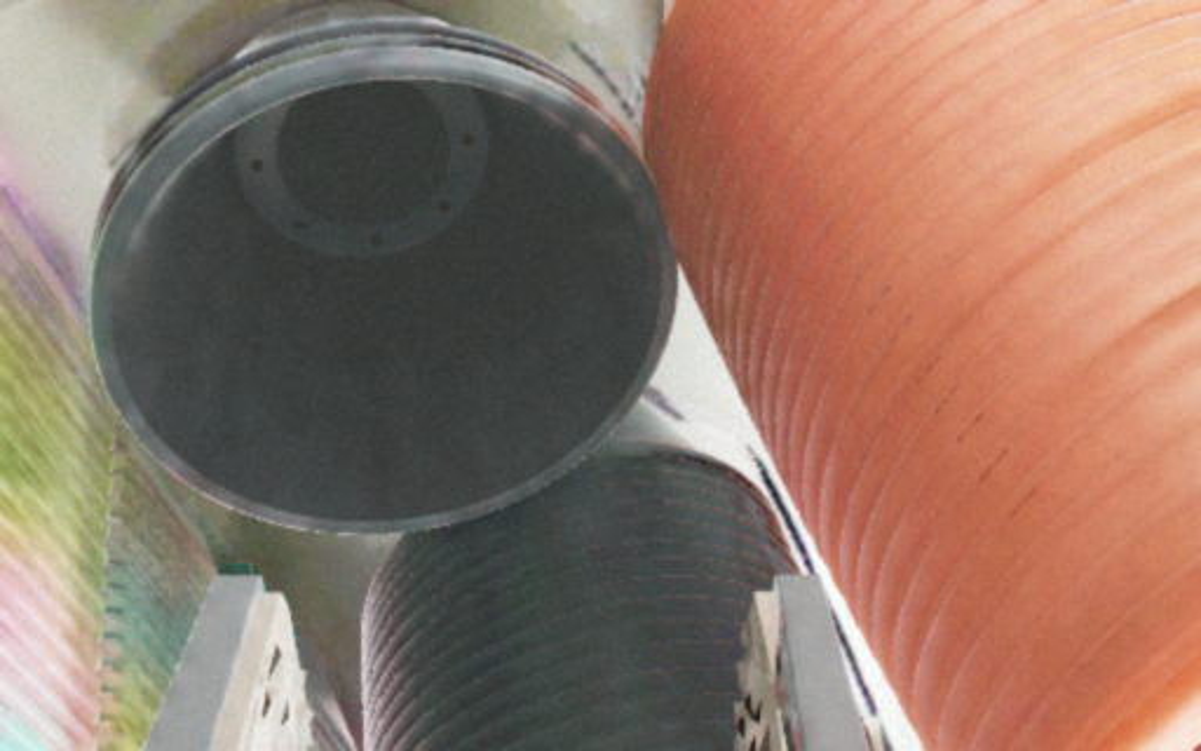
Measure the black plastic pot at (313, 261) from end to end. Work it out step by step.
Actual size ≈ 29.6 cm
Edges: (89, 291), (677, 291)
Apparent size = 677 - 89 = 588 px
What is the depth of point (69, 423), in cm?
72.2
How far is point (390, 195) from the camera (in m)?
0.820
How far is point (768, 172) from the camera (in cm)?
52.9
